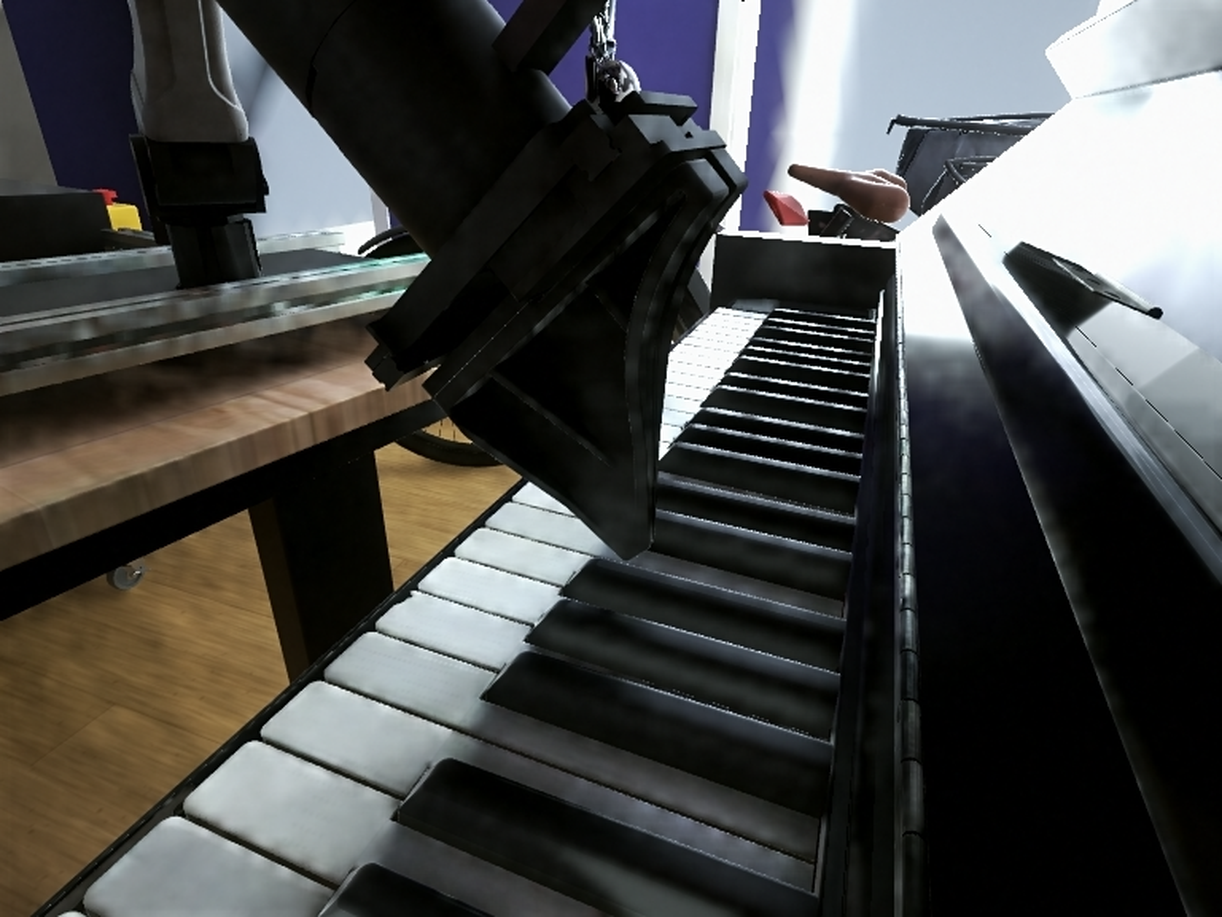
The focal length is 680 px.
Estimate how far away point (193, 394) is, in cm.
54.2
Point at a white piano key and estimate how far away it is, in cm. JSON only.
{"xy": [454, 701], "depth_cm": 19.5}
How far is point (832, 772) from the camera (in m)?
0.16
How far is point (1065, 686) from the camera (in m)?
0.09
